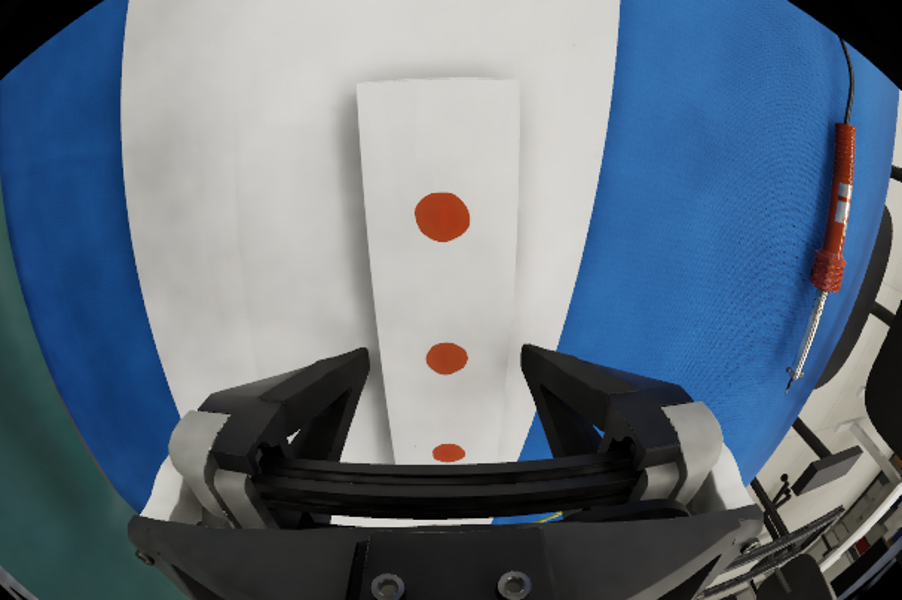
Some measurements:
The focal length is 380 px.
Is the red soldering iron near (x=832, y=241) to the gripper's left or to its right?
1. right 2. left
1

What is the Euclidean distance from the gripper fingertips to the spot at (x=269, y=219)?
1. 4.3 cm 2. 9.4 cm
2

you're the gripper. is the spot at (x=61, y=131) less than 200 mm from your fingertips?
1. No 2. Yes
1

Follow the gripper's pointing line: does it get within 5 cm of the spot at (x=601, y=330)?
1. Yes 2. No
2

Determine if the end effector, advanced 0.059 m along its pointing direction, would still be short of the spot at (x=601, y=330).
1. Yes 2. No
2

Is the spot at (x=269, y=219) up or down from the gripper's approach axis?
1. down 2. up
2

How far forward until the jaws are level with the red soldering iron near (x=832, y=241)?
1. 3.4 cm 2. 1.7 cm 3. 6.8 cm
2

